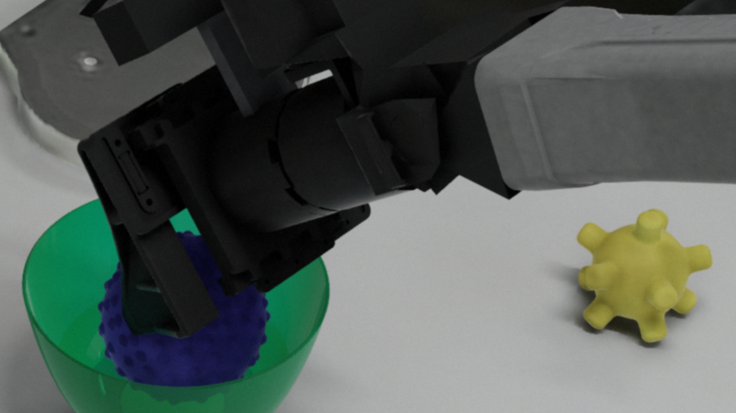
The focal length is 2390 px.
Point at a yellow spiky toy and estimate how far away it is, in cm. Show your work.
Location: (640, 290)
Endpoints: (580, 285), (709, 267)
Size in the image = sqrt((709 - 580)**2 + (285 - 267)**2) = 130 px
True size ~ 7.2 cm
Distance = focal length * true size / size in the image = 2390 * 7.2 / 130 = 132.4 cm
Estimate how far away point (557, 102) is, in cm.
89.2
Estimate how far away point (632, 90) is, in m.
0.867
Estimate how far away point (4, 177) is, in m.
1.353
